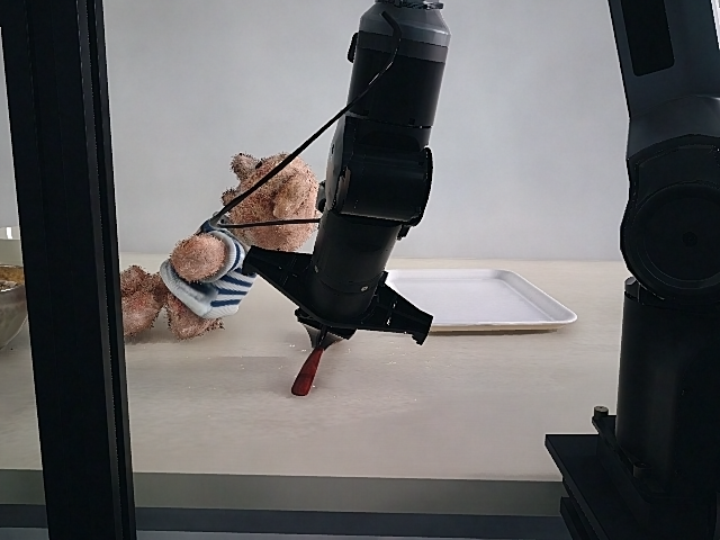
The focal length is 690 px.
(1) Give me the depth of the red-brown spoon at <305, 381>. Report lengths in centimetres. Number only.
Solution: 56.7
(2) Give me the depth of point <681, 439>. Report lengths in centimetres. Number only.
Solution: 31.3
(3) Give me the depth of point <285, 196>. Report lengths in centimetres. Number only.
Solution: 64.3
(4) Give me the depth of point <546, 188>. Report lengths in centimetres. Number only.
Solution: 109.4
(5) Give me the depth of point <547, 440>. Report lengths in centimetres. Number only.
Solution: 43.6
